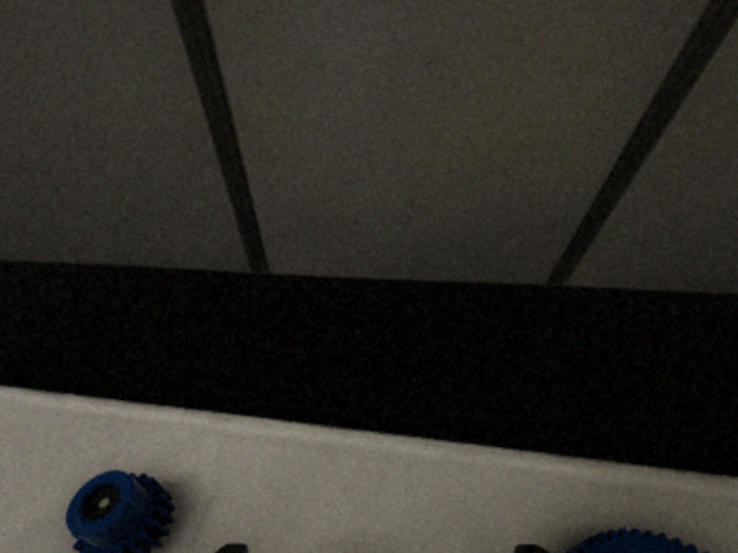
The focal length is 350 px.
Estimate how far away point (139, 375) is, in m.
0.15
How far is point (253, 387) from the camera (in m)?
0.14
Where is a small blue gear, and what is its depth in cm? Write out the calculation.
Position in the image: (135, 520)
Opposite edges: (84, 485), (150, 552)
Span in the image = √((150 − 84)² + (552 − 485)²) = 94 px
Actual span ≈ 2.6 cm
Depth = focal length × actual span ÷ span in the image = 350 × 2.6 ÷ 94 = 9.7 cm
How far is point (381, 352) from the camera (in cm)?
15.8
